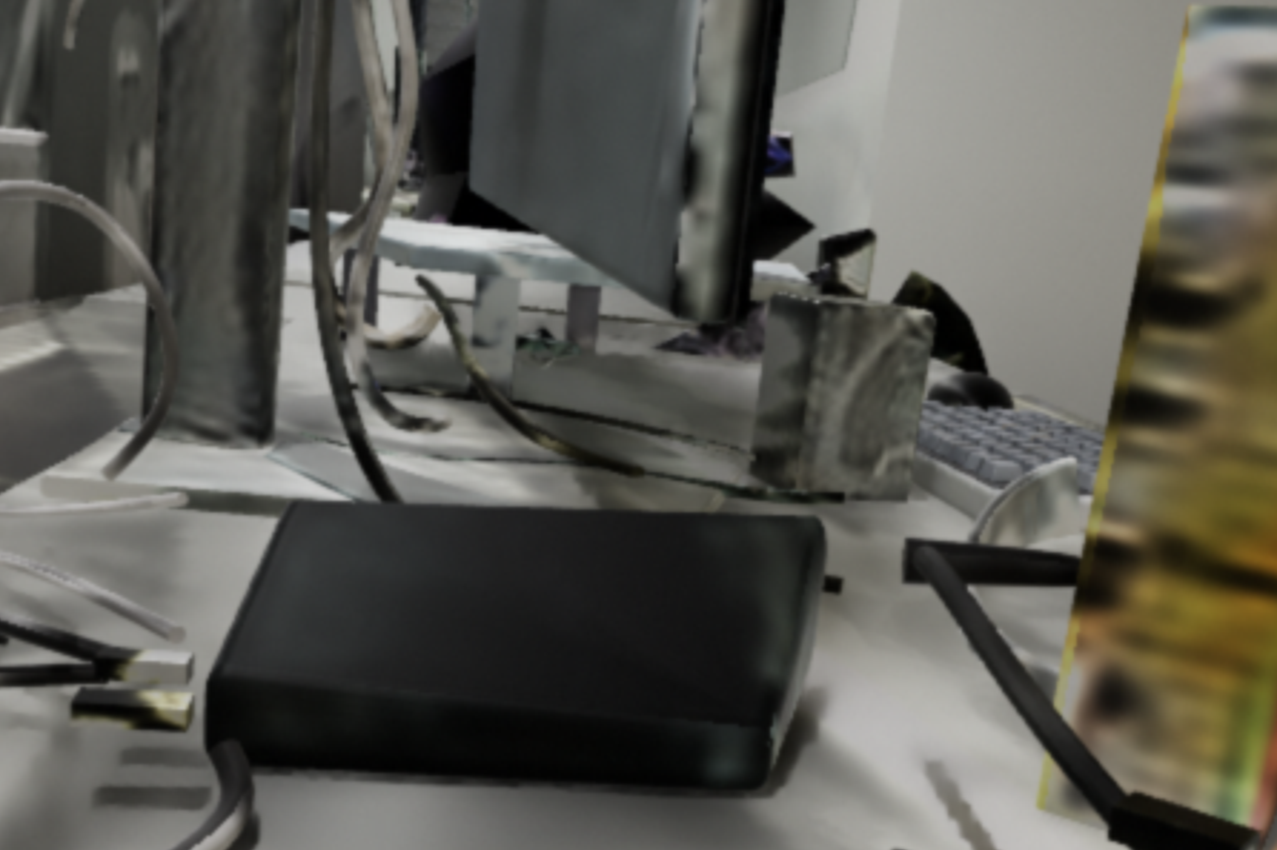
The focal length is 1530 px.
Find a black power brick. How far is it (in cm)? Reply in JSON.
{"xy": [717, 636], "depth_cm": 34.6}
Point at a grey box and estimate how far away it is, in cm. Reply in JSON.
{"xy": [857, 410], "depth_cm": 68.5}
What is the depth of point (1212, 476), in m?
0.31
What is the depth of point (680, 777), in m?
0.32
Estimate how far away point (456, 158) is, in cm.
134.1
